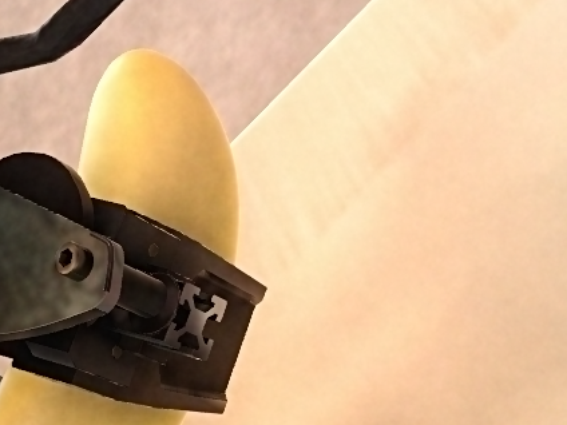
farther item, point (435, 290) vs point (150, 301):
point (435, 290)
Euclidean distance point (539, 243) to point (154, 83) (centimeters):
7
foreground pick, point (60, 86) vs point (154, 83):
point (154, 83)
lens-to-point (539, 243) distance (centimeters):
53
